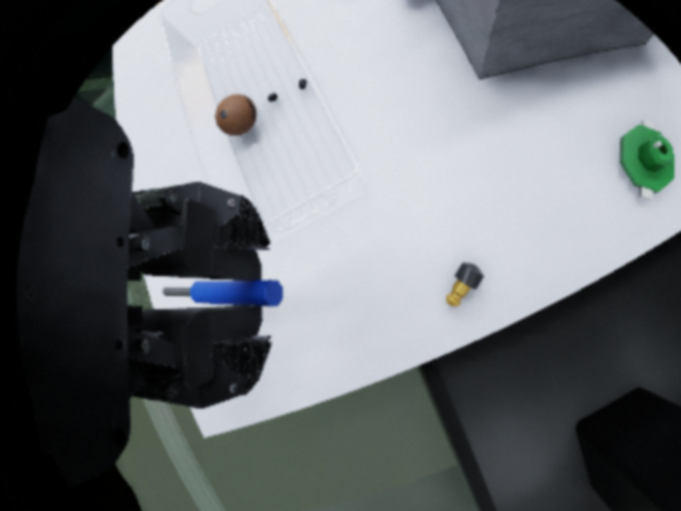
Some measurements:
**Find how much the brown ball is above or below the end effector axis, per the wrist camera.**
14.6 cm up.

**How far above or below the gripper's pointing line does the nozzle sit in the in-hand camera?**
1.0 cm up.

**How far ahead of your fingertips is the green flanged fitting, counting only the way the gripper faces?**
6.8 cm.

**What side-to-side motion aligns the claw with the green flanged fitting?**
28.2 cm right.

